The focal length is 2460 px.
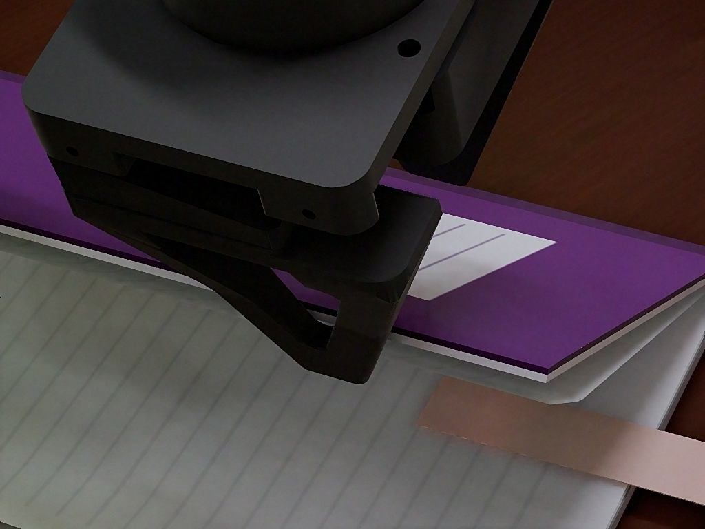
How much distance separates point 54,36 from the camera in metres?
0.423

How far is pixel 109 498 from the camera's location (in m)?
0.561

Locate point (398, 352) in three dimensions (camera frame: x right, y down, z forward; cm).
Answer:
(1.0, 1.8, 50.9)

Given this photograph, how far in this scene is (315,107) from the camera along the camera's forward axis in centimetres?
40.4

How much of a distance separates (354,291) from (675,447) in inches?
6.35

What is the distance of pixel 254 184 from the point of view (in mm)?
402

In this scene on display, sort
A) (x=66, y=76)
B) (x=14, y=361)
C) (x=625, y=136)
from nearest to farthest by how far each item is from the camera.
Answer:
(x=66, y=76) < (x=14, y=361) < (x=625, y=136)

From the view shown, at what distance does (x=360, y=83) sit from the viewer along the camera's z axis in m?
0.406

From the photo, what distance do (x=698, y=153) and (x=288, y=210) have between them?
27.2 centimetres

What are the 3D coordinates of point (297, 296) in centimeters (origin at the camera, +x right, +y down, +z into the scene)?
(-1.1, 0.6, 49.0)

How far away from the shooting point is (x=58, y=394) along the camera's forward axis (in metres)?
0.588

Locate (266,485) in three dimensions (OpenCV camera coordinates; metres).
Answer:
(-0.020, 0.050, 0.562)

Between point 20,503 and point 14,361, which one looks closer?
point 20,503

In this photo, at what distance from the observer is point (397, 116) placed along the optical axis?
0.400 meters

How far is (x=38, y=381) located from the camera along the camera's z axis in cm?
59.1

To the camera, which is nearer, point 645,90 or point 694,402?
point 694,402

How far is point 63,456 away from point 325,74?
19.2 centimetres

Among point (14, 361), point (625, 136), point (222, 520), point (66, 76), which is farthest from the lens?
point (625, 136)

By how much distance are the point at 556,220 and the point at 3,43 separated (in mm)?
190

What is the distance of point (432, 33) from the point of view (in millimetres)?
410

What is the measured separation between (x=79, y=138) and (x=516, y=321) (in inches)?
4.78

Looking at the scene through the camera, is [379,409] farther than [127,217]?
Yes

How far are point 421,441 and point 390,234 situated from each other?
15.5cm
